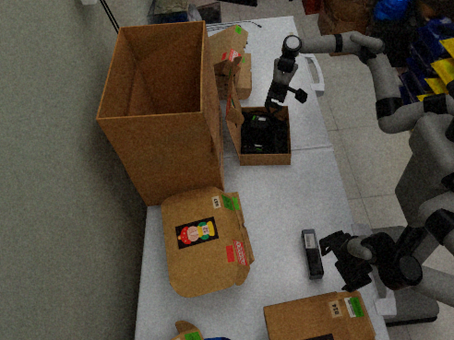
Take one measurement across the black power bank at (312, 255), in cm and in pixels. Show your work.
Physical span ≈ 15.8 cm
Opposite edges: (307, 229), (317, 278)
Span in pixels = √((317 − 307)² + (278 − 229)²) = 50 px
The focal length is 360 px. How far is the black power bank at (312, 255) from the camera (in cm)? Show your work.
Distance = focal length × physical span / span in pixels = 360 × 15.8 / 50 = 113.8 cm
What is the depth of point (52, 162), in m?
0.888
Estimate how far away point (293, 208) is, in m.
1.313
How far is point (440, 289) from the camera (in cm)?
68.8
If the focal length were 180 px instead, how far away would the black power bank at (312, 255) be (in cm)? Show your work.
Distance = focal length × physical span / span in pixels = 180 × 15.8 / 50 = 56.9 cm
